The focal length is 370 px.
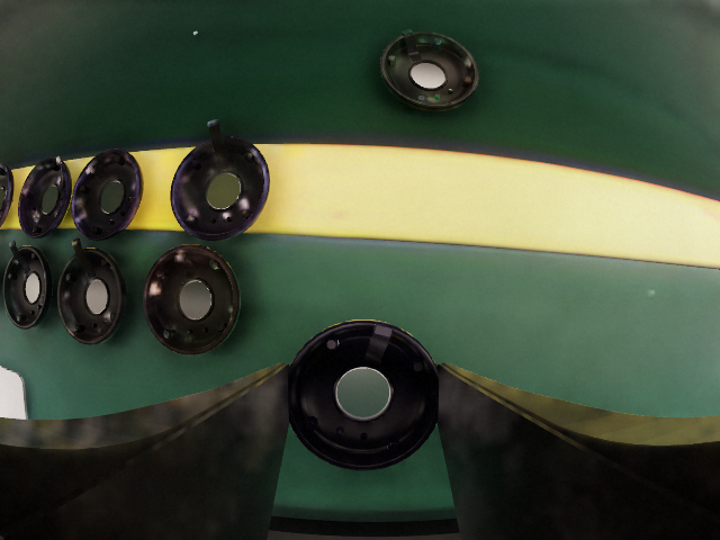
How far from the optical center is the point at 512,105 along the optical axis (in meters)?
0.149

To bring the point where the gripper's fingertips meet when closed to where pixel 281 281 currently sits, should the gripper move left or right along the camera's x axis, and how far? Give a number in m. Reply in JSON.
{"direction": "left", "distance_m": 0.030}

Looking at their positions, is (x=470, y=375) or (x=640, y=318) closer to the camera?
(x=470, y=375)

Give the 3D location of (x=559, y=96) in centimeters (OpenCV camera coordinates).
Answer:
(9.8, -8.5, 14.9)

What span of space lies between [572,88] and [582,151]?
3.6cm

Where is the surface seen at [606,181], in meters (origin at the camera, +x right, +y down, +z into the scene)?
(0.115, -0.041, 0.142)

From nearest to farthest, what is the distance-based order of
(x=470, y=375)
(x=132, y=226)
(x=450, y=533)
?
(x=470, y=375) → (x=450, y=533) → (x=132, y=226)

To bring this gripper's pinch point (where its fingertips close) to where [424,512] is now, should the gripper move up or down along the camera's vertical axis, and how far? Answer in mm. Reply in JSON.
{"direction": "down", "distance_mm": 72}

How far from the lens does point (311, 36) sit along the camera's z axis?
154 millimetres

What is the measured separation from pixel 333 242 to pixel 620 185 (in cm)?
13.7

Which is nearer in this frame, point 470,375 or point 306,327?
point 470,375

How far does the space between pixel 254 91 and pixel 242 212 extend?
6.0cm

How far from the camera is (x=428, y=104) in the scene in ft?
0.455

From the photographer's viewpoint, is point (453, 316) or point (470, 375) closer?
point (470, 375)

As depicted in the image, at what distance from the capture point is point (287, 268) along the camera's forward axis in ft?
0.465

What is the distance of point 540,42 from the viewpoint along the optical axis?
0.501 feet

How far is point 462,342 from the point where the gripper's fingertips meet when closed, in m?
0.054

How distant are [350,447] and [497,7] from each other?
0.215 m

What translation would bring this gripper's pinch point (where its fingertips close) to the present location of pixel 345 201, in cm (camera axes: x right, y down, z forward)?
(-0.5, -5.6, 4.2)

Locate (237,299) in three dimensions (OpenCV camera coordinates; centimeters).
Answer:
(-4.5, 1.1, 13.2)

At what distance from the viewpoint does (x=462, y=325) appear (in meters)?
0.138

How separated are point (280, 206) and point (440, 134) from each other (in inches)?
2.89

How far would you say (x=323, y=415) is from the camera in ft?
0.332

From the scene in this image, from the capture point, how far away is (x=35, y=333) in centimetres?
14.1

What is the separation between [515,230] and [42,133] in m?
0.264

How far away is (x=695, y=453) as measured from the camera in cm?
1.7

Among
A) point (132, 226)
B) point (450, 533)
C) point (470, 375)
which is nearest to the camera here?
point (470, 375)
